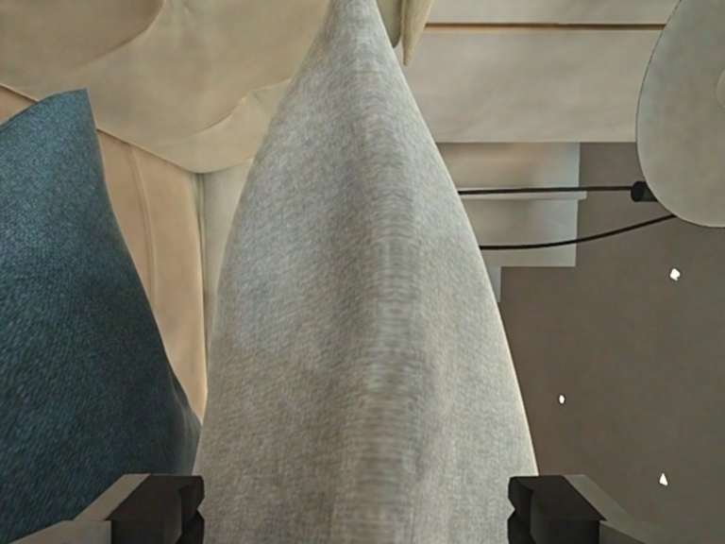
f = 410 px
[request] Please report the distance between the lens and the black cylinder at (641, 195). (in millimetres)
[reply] 1330 mm
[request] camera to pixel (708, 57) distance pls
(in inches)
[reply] 25.9 in
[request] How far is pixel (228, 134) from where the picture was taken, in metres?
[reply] 0.570 m
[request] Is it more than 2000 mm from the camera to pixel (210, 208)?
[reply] Nope
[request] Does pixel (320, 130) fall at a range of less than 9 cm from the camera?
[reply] Nope
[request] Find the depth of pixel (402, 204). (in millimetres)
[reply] 117 mm
